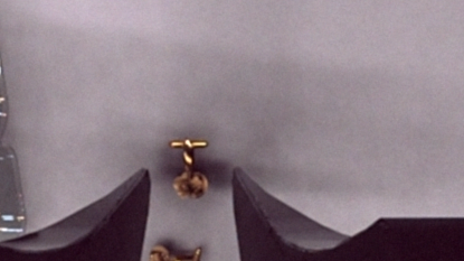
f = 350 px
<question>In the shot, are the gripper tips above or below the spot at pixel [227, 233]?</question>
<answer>above</answer>
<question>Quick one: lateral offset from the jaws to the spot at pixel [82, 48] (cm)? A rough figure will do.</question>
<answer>left: 4</answer>
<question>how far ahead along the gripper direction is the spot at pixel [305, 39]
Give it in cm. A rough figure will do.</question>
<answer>3</answer>
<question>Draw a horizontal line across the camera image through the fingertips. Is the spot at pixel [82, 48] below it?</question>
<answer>no</answer>
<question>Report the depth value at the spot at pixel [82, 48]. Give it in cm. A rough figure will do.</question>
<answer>14</answer>
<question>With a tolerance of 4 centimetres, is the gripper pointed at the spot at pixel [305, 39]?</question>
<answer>no</answer>
